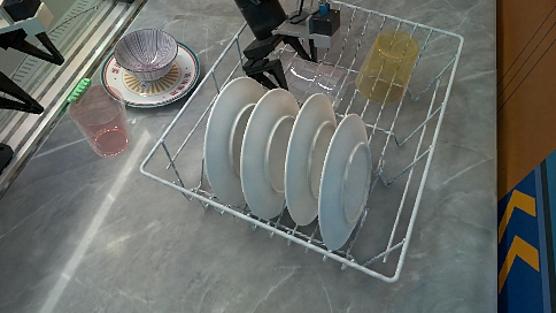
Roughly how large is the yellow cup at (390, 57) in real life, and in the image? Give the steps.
True span ≈ 11.6 cm
Opposite edges: (373, 102), (401, 32)
Apparent span = √((401 − 373)² + (102 − 32)²) = 75 px
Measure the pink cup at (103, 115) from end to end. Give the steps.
True span ≈ 11.3 cm
Opposite edges: (85, 88), (125, 149)
Apparent span = √((125 − 85)² + (149 − 88)²) = 73 px
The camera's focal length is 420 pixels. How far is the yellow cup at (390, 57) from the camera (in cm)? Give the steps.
Distance from the camera = focal length × true span ÷ apparent span = 420 × 11.6 ÷ 75 = 65.0 cm
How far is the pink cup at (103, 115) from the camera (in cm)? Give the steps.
Distance from the camera = focal length × true span ÷ apparent span = 420 × 11.3 ÷ 73 = 65.0 cm
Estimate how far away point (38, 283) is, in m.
0.57
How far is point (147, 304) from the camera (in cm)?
55.6
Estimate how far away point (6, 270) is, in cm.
58.3
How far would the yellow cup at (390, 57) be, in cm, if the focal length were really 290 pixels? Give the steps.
Distance from the camera = focal length × true span ÷ apparent span = 290 × 11.6 ÷ 75 = 44.9 cm
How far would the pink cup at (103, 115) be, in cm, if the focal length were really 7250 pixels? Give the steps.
Distance from the camera = focal length × true span ÷ apparent span = 7250 × 11.3 ÷ 73 = 1122.3 cm
